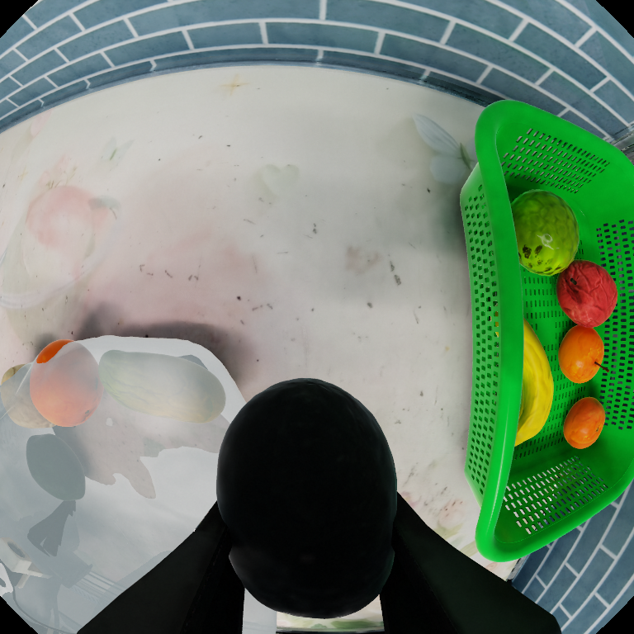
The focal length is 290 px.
need distance the orange fruit at pixel <577, 433> to the green plastic basket at pixel <493, 132> Answer: 12.0 in
Distance from camera to the red apple at pixel <594, 304>: does it exceed 15 in? (Y/N) Answer: N
Find which of the point at <418, 158> and the point at <228, 441> lies farther from the camera. Answer: The point at <418, 158>
I need to know if the orange fruit at pixel <577, 433> is closer than 20 in to the camera. (Y/N) Answer: Y
How much distance lies between the small orange at pixel <584, 366> and the dark avocado at pixel <276, 500>, point to point? Answer: 12.3 in
